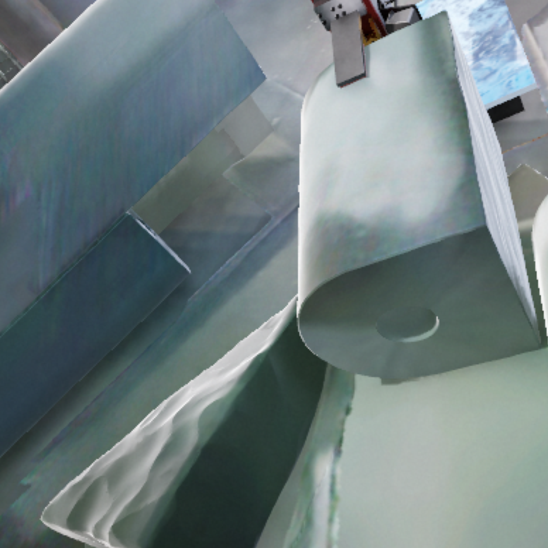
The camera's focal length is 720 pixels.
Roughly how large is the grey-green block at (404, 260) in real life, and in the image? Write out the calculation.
Actual size ~ 24.2 cm
Endpoints: (365, 72), (428, 375)
Apparent size = sqrt((428 - 365)**2 + (375 - 72)**2) = 309 px
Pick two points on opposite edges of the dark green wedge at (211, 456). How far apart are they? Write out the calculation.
Actual size ~ 13.6 cm
Endpoints: (164, 401), (266, 520)
Apparent size = sqrt((266 - 164)**2 + (520 - 401)**2) = 157 px
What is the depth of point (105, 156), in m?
0.777
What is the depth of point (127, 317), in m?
0.895
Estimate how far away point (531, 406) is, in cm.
52.6
